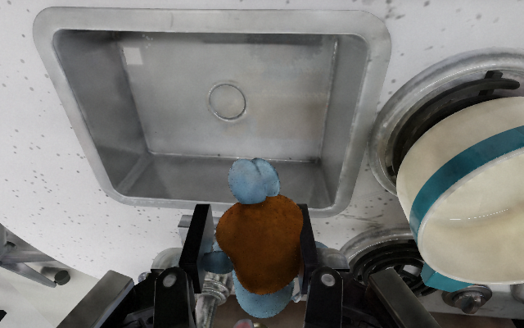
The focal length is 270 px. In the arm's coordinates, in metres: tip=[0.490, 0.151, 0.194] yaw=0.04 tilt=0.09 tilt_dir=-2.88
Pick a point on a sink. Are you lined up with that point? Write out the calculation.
Sink: at (245, 66)
Where the gripper would land: (270, 96)
Error right in the image ≈ -0.026 m
Error up in the image ≈ 0.029 m
Image right, in the arm's axes = (cos(yaw), sin(yaw)) = (cos(0.04), sin(0.04)) = (0.999, 0.040)
Image up, in the arm's axes = (-sin(yaw), cos(yaw)) = (-0.040, 0.999)
Move = error right · image right + error up · image up = -0.026 · (0.999, 0.040) + 0.029 · (-0.040, 0.999) = (-0.027, 0.028) m
Target = tip + move = (0.490, 0.151) + (-0.027, 0.028) = (0.463, 0.179) m
Length of the move = √((-0.027)² + 0.028²) = 0.039 m
Lined up (within 0.02 m)? 0.039 ≥ 0.02, so no
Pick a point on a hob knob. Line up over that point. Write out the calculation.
Hob knob: at (470, 302)
Where the gripper would land: (270, 96)
Error right in the image ≈ 0.248 m
Error up in the image ≈ -0.217 m
Image right, in the arm's axes = (cos(yaw), sin(yaw)) = (cos(0.04), sin(0.04)) = (0.999, 0.040)
Image up, in the arm's axes = (-sin(yaw), cos(yaw)) = (-0.040, 0.999)
Move = error right · image right + error up · image up = 0.248 · (0.999, 0.040) + (-0.217) · (-0.040, 0.999) = (0.256, -0.207) m
Target = tip + move = (0.490, 0.151) + (0.256, -0.207) = (0.746, -0.056) m
Length of the move = √(0.256² + (-0.207)²) = 0.329 m
Lined up to begin with (within 0.02 m)? 0.329 ≥ 0.02, so no
